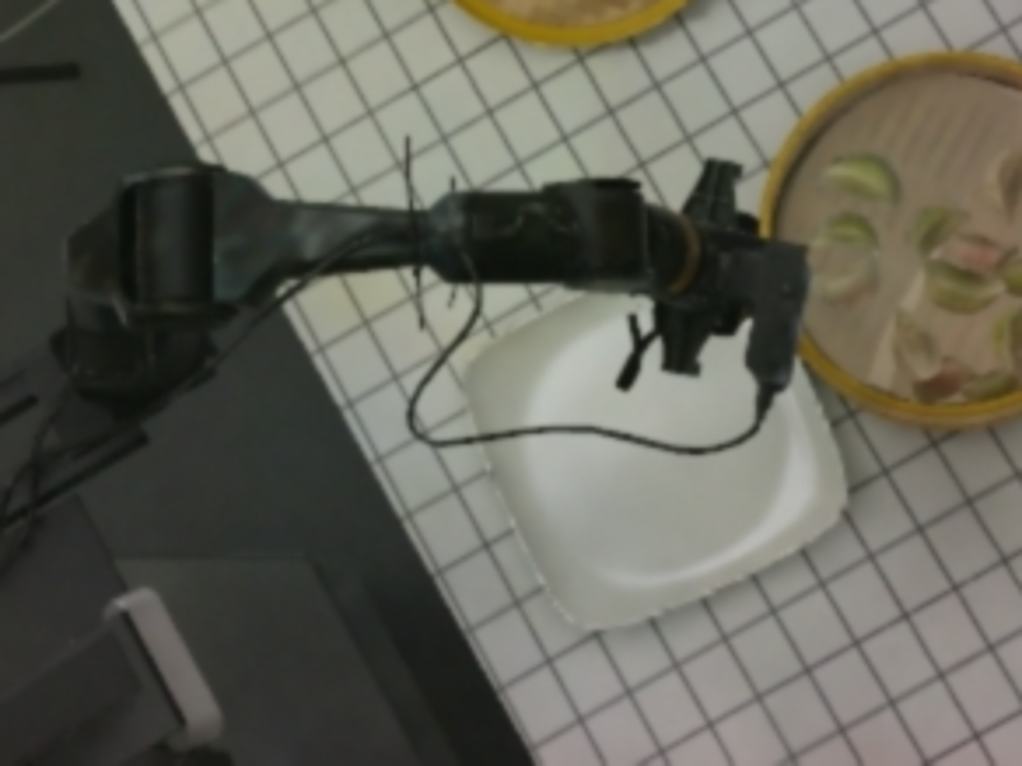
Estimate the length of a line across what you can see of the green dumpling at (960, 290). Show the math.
Actual span ≈ 5.1 cm
Endpoints: (924, 278), (993, 301)
Span in the image = √((993 - 924)² + (301 - 278)²) = 73 px
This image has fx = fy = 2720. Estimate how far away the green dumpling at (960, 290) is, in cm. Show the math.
Distance from the camera = focal length × actual span / span in the image = 2720 × 5.1 / 73 = 190.0 cm
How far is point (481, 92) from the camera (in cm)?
205.1
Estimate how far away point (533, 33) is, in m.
2.041
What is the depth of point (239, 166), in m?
2.078
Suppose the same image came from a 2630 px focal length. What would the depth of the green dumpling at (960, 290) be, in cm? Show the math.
Distance from the camera = focal length × actual span / span in the image = 2630 × 5.1 / 73 = 183.7 cm
